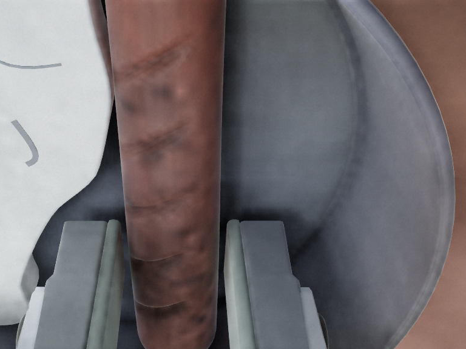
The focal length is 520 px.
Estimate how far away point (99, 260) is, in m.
0.10
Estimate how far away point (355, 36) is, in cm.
9.0
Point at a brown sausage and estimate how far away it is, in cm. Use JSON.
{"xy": [152, 143], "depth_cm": 9.0}
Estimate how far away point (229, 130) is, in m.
0.11
